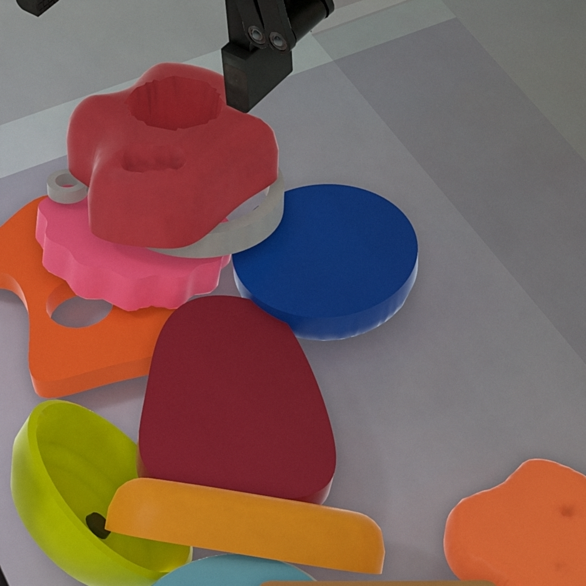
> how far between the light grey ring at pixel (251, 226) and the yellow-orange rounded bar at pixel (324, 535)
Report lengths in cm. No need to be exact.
Approximately 10 cm.
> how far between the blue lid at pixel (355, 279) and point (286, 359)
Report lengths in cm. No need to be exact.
Approximately 3 cm.
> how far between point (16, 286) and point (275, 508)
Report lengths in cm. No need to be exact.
Approximately 12 cm.
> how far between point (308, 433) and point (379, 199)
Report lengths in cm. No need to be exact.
Approximately 8 cm.
